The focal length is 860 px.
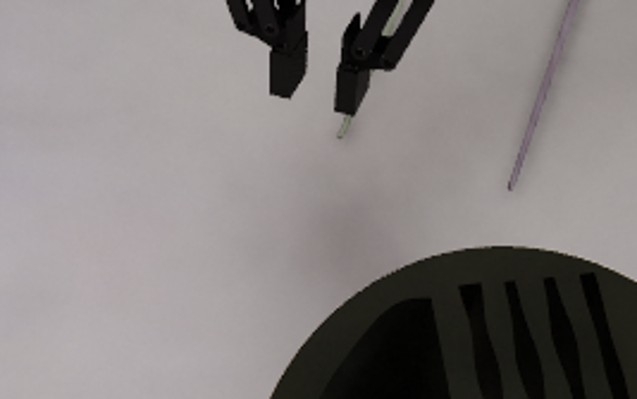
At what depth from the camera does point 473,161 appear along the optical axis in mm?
482

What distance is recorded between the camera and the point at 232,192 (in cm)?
47.9

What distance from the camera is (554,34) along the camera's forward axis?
1.701ft

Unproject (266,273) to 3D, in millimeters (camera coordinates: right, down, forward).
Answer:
(-26, 38, 458)

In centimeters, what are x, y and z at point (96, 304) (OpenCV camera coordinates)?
(-11.0, 5.3, 45.4)

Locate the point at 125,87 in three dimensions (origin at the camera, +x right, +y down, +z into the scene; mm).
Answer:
(-110, -65, 510)

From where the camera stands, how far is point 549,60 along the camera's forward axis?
504mm

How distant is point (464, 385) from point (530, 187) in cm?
26.1

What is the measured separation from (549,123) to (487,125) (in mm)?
37

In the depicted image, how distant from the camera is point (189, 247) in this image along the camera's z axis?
1.527 ft

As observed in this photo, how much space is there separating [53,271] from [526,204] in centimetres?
25.2

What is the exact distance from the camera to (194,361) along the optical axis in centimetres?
43.9

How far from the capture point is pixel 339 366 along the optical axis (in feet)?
0.78

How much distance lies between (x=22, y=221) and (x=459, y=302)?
0.30m

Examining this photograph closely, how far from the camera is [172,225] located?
18.55 inches

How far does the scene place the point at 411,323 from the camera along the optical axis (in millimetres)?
265
